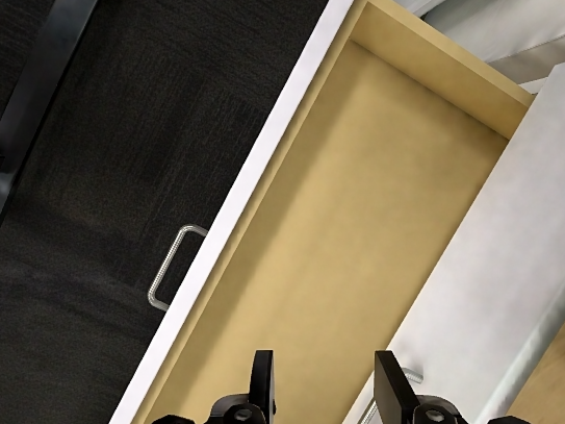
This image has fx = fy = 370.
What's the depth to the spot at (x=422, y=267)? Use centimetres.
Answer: 49.9 cm
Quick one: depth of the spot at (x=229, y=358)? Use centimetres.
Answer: 49.4 cm
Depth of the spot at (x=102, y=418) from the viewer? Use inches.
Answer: 43.4 in
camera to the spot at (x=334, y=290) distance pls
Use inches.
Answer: 19.4 in
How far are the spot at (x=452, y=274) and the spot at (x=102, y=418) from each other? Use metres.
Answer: 1.173 m
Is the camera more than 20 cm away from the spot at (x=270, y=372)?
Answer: nope
